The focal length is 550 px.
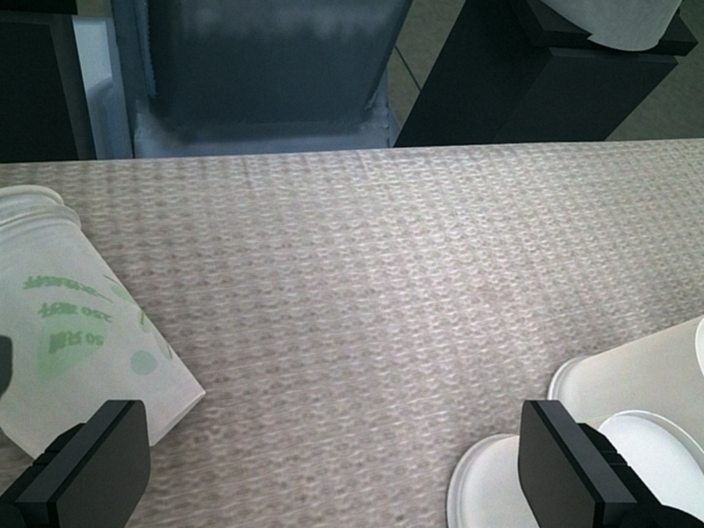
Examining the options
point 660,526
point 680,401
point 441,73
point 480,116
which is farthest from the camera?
point 441,73

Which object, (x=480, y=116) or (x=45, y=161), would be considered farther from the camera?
(x=480, y=116)

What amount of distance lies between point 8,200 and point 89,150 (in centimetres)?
37.3

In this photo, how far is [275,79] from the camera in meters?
0.456

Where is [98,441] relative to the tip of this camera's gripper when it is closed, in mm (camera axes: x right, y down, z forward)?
(-43, -5, -27)

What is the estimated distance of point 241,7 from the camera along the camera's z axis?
1.270 feet

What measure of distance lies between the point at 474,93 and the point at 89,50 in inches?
21.93

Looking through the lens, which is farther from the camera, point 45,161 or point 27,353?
point 45,161

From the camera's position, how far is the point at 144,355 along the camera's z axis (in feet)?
0.611

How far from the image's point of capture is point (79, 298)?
0.595 feet

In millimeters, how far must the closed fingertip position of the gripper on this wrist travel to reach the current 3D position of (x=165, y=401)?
77

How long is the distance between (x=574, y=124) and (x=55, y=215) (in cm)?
48.3

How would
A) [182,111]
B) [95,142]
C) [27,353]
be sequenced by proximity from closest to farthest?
1. [27,353]
2. [182,111]
3. [95,142]

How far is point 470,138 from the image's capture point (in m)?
0.560

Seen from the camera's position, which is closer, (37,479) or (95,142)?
(37,479)

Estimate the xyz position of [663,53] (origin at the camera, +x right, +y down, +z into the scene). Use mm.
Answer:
(278, -188, 489)

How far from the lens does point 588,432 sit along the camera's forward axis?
114 millimetres

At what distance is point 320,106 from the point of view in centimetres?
50.3

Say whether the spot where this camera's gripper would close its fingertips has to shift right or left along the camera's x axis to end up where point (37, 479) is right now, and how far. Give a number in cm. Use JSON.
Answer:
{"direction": "left", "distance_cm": 4.8}

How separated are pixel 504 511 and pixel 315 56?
1.207ft

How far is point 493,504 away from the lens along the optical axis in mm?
210

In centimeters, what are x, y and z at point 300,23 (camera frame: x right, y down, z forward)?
(-3.9, -18.1, 41.5)

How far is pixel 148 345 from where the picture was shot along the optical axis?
190 mm

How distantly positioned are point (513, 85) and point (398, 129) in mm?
380

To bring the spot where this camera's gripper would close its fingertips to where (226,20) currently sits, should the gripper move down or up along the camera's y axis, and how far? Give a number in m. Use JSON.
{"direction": "up", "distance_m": 0.212}

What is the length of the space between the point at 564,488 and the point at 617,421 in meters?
0.104

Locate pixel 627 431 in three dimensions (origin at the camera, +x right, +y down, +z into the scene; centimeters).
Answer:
(9.4, 5.7, 18.7)
